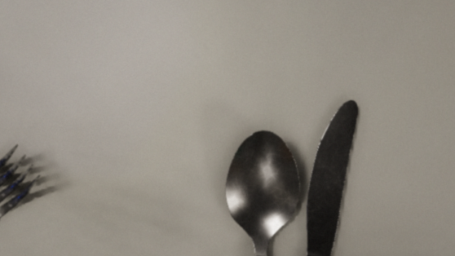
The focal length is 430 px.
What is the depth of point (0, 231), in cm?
24.9
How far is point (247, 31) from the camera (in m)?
0.230
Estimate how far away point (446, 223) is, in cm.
24.6
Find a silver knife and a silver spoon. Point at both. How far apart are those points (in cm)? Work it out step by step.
Silver knife: pixel (334, 146), depth ≈ 23.5 cm
Silver spoon: pixel (276, 196), depth ≈ 24.1 cm
Gap across the image ≈ 4.2 cm
Depth gap = 24.1 - 23.5 = 0.6 cm
Distance = √(gap across the image² + depth gap²) = √(4.2² + 0.6²) = 4.2 cm
